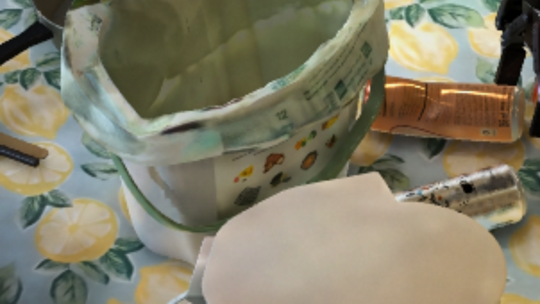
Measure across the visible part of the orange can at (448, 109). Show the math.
True span ~ 5.5 cm
Opposite edges: (446, 139), (450, 82)
Apparent span = sqrt((450 - 446)**2 + (139 - 82)**2) = 57 px
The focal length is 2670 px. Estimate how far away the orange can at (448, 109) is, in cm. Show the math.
Depth = focal length * true span / apparent span = 2670 * 5.5 / 57 = 257.6 cm
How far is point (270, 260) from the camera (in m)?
2.045
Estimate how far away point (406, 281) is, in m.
2.022
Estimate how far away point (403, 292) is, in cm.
201.4
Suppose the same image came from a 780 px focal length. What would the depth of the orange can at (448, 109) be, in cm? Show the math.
Depth = focal length * true span / apparent span = 780 * 5.5 / 57 = 75.3 cm
